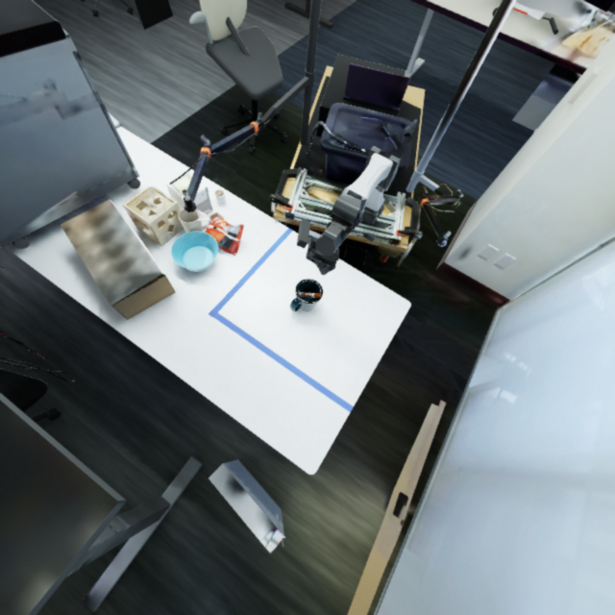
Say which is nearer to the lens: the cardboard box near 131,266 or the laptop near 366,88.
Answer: The cardboard box.
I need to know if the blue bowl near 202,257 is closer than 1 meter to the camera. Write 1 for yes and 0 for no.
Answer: 0
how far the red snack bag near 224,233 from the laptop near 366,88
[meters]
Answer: 0.93 meters.
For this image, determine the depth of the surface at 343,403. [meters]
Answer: 1.08 meters.
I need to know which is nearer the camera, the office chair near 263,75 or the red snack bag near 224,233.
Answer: The red snack bag.
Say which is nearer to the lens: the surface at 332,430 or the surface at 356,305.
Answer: The surface at 332,430.
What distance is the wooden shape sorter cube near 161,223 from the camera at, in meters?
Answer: 1.31 meters.
